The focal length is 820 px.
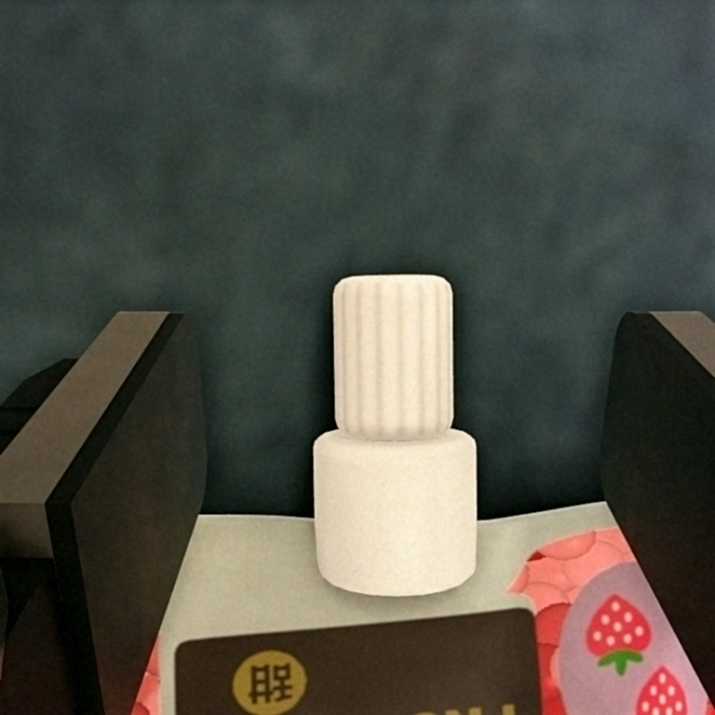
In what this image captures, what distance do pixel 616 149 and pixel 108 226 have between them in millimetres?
65

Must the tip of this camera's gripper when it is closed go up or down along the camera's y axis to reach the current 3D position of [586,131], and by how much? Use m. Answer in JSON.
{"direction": "up", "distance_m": 0.035}

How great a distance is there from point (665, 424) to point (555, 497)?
0.04 m

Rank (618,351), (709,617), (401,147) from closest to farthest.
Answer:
(709,617), (618,351), (401,147)

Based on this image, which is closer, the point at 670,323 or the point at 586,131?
the point at 670,323

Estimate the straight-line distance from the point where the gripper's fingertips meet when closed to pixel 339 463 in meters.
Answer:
0.01

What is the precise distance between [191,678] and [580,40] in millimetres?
90

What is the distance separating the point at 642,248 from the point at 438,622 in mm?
53

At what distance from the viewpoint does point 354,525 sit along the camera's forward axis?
0.09 meters

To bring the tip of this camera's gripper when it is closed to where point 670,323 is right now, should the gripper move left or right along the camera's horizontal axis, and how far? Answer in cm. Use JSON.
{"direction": "right", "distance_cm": 2.4}

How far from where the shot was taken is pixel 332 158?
0.344 feet

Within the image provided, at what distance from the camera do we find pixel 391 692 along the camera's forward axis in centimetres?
9.1

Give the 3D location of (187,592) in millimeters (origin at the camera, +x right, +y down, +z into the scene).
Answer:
(-19, 27, 93)

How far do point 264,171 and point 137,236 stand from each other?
1.8cm

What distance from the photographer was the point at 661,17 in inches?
4.09

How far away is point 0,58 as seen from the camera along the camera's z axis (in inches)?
4.09

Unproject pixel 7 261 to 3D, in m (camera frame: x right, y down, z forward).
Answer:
(-0.045, -0.012, 0.105)

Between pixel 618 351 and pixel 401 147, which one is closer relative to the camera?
pixel 618 351

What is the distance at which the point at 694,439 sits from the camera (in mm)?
66

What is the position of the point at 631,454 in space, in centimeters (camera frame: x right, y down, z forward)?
(2.7, 1.0, 8.1)

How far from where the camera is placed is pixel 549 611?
0.09 metres

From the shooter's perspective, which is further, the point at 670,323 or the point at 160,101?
the point at 160,101

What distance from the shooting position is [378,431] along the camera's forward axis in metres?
0.09

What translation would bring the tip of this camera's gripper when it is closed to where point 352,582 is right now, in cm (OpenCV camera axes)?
(-0.6, 1.8, 0.6)

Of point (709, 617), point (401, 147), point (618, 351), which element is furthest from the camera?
point (401, 147)

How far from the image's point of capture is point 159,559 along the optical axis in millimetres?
71

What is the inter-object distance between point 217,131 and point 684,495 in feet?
0.23
